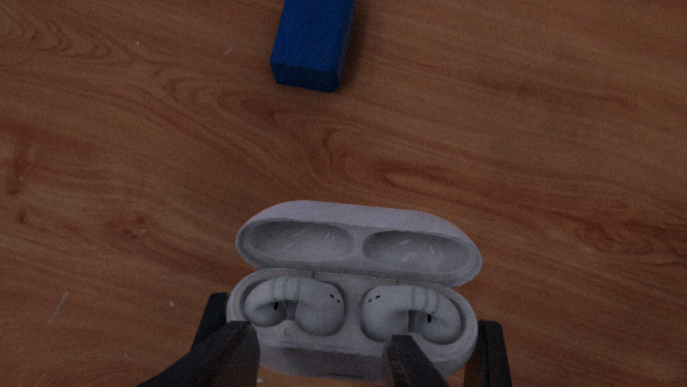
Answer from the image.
What is the fingertip distance to the blue toy brick?
(A) 48 cm (B) 31 cm
(B) 31 cm
What is the fingertip distance to the white wireless earbud seen at [259, 305]?
(A) 3 cm (B) 6 cm (C) 2 cm
(A) 3 cm
What is the fingertip distance to the spot at pixel [367, 172]?
(A) 29 cm (B) 59 cm
(A) 29 cm
What is the fingertip distance to the spot at pixel [488, 241]?
(A) 28 cm (B) 13 cm
(A) 28 cm
